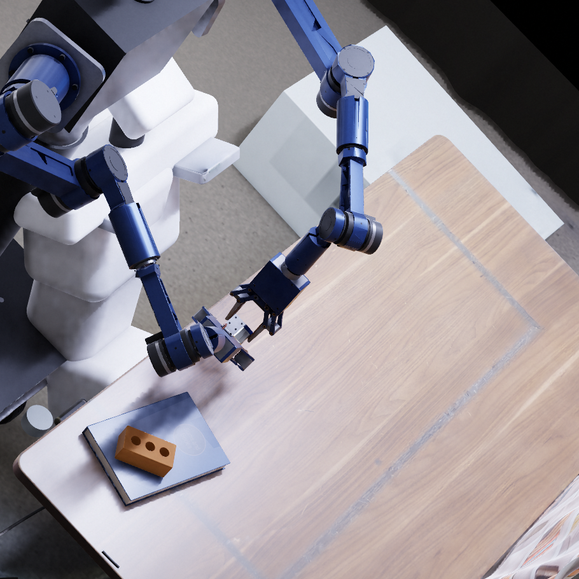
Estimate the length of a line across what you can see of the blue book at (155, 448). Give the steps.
Actual size ≈ 16.5 cm
Edges: (140, 407), (171, 489)
Apparent size = √((171 − 140)² + (489 − 407)²) = 88 px
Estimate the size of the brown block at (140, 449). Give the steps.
Actual size ≈ 10.9 cm
Edges: (117, 440), (173, 462)
Apparent size = √((173 − 117)² + (462 − 440)²) = 60 px
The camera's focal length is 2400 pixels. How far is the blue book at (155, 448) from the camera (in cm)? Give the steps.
Distance from the camera = focal length × actual size / apparent size = 2400 × 16.5 / 88 = 450.0 cm
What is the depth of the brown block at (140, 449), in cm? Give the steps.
Distance from the camera = focal length × actual size / apparent size = 2400 × 10.9 / 60 = 436.0 cm
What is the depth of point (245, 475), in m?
4.494
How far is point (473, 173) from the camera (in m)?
5.264
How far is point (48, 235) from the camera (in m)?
4.675
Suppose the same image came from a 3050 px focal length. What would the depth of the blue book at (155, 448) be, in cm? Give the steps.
Distance from the camera = focal length × actual size / apparent size = 3050 × 16.5 / 88 = 571.9 cm
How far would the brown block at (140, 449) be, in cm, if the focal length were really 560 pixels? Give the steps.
Distance from the camera = focal length × actual size / apparent size = 560 × 10.9 / 60 = 101.7 cm
